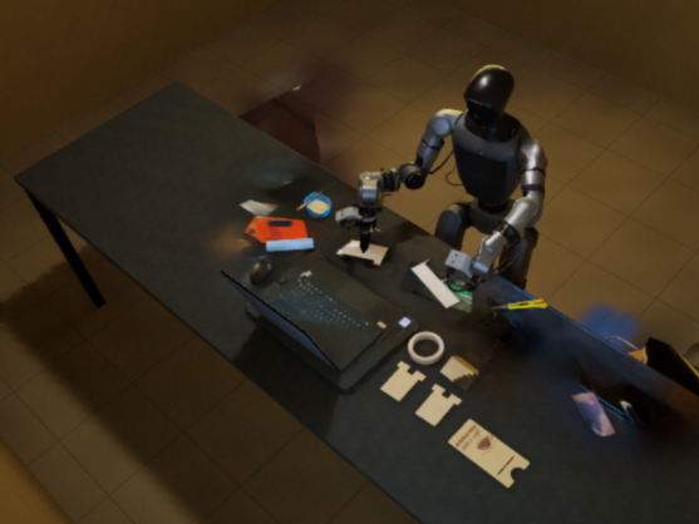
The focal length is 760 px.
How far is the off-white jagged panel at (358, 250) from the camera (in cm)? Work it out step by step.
Actual size ≈ 14.8 cm
Opposite edges: (341, 247), (386, 257)
Size in the image = sqrt((386 - 341)^2 + (257 - 247)^2) = 46 px
Distance = focal length * actual size / size in the image = 760 * 14.8 / 46 = 244.5 cm
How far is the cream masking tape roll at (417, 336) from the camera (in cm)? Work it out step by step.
Actual size ≈ 9.8 cm
Opposite edges: (408, 348), (443, 348)
Size in the image = 443 - 408 = 35 px
Distance = focal length * actual size / size in the image = 760 * 9.8 / 35 = 212.8 cm
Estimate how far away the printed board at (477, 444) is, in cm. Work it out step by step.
Actual size ≈ 16.8 cm
Opposite edges: (458, 430), (511, 470)
Size in the image = sqrt((511 - 458)^2 + (470 - 430)^2) = 66 px
Distance = focal length * actual size / size in the image = 760 * 16.8 / 66 = 193.5 cm
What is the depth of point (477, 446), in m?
1.893
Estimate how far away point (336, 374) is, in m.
2.034
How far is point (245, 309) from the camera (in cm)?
220.5
